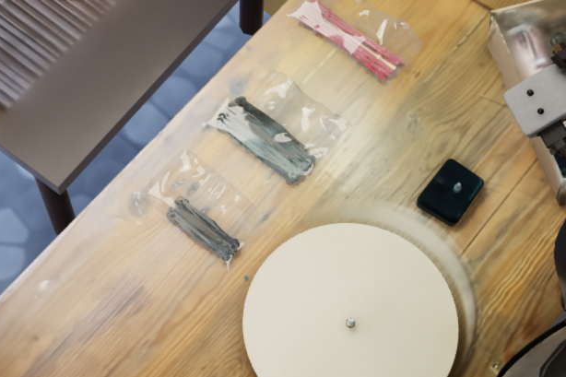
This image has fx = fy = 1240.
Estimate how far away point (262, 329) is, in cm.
121.2
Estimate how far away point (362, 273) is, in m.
1.232
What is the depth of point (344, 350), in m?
1.203
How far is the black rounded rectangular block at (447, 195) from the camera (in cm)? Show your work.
Physical size ≈ 6.2 cm
Edges: (433, 216), (467, 168)
Size in the image = √((467 - 433)² + (216 - 168)²) = 59 px
Depth = focal length × physical size / size in the image = 1240 × 6.2 / 59 = 130.3 cm
